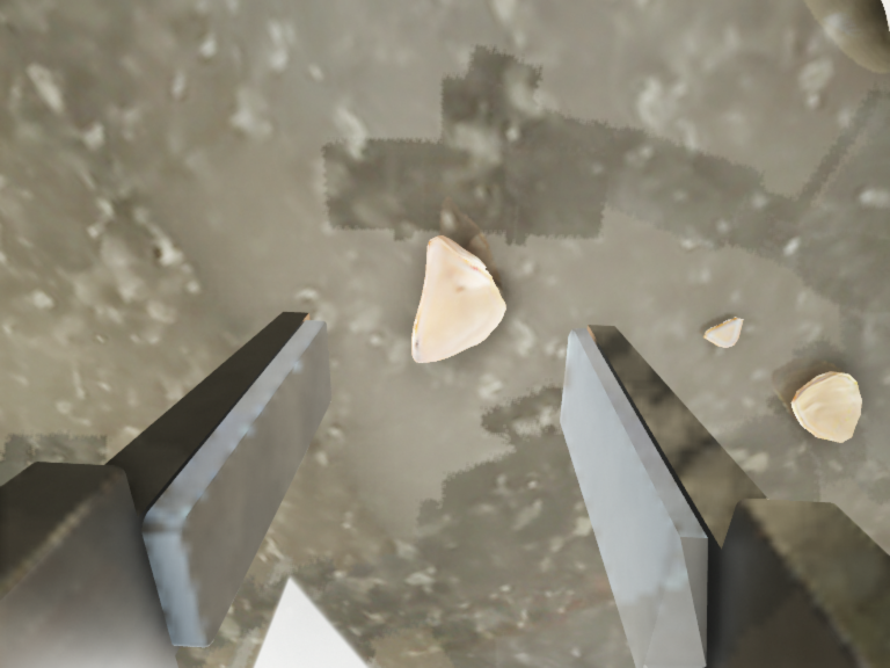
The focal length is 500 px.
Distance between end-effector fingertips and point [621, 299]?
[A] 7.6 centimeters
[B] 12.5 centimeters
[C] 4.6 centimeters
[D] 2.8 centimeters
[A]

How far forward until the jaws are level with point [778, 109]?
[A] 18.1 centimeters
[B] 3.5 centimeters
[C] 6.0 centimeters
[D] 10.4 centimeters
[C]

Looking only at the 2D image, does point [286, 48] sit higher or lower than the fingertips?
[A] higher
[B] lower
[A]

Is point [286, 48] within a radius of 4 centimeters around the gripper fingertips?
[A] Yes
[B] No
[B]

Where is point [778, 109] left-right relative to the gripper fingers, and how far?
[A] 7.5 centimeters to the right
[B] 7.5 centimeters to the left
[A]

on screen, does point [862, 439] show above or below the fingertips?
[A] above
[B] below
[B]

